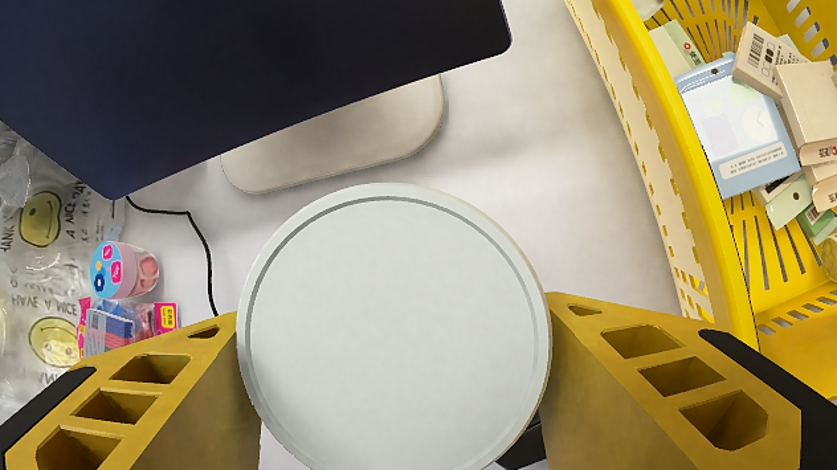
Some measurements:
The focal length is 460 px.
[INFO] depth at the small beige box located at (752, 57): 26.0 cm
[INFO] the small beige box located at (752, 57) lateral offset from jaws: right 29.4 cm
